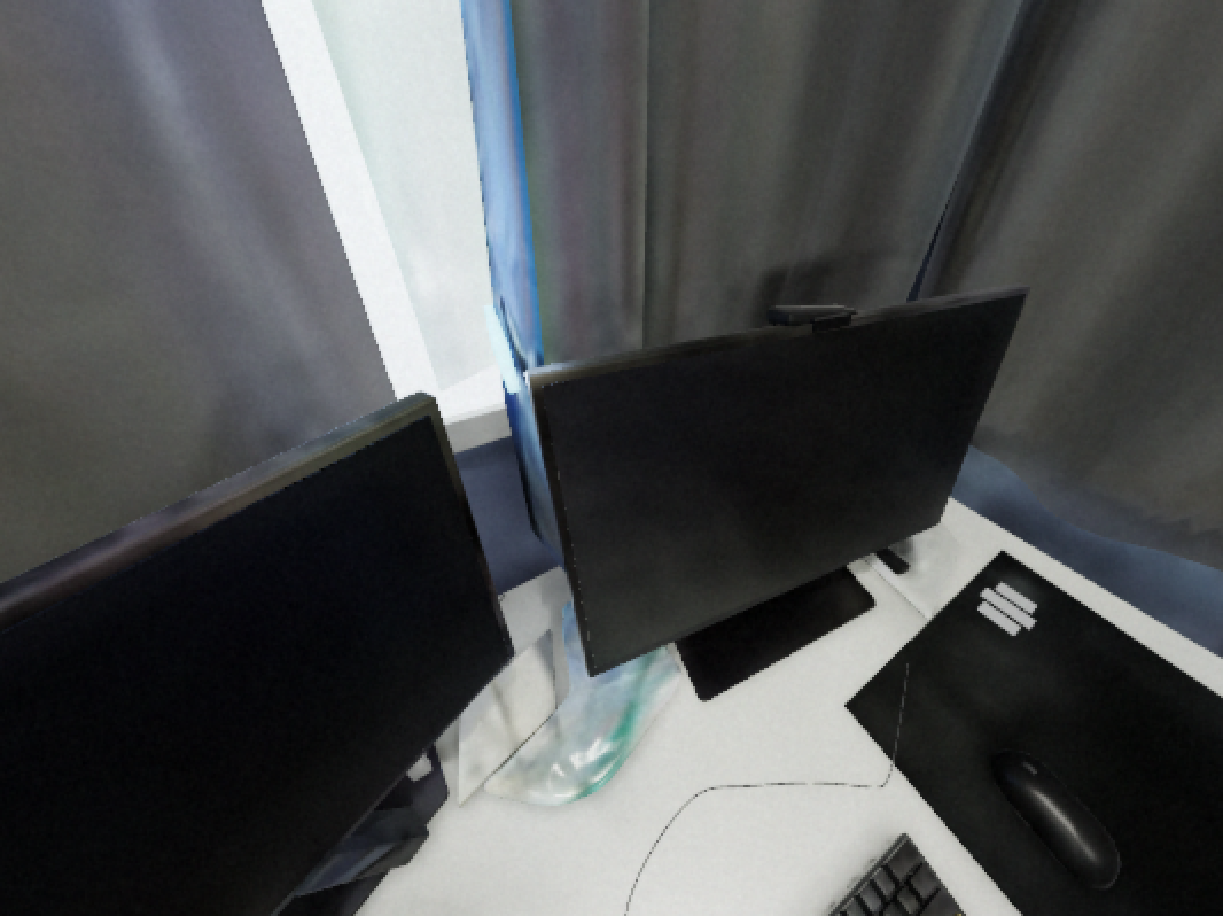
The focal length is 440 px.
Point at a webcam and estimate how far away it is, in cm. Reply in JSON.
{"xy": [815, 317], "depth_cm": 38.5}
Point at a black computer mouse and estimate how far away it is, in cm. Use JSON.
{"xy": [1054, 829], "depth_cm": 43.6}
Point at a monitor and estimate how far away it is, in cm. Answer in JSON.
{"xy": [655, 471], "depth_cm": 38.2}
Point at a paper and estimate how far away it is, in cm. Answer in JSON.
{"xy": [499, 701], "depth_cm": 51.8}
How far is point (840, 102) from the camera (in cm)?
41.2
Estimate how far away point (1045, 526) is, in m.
0.81
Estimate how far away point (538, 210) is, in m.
0.29
